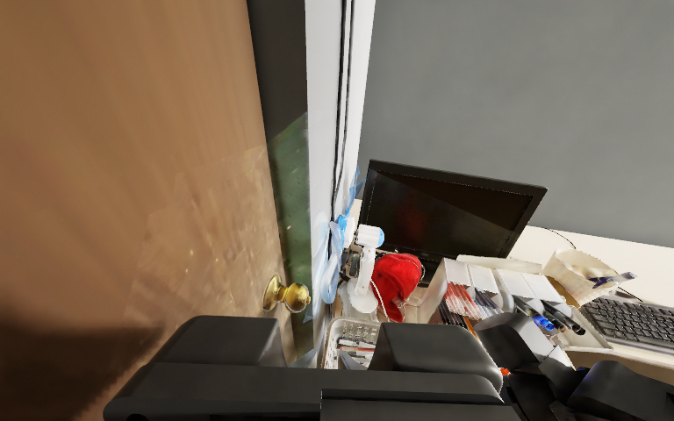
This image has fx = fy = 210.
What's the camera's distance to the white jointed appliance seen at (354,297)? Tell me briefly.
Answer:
52.3 centimetres, roughly.
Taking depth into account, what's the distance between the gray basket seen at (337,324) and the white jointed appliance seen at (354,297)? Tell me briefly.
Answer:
Around 7.3 centimetres, point to point.
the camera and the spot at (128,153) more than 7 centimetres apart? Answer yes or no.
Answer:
yes
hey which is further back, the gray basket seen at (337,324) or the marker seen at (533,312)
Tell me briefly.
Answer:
The gray basket is deeper.
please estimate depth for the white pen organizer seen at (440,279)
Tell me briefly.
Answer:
About 46.6 centimetres.
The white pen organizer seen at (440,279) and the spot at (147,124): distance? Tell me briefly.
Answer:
My estimate is 52.1 centimetres.
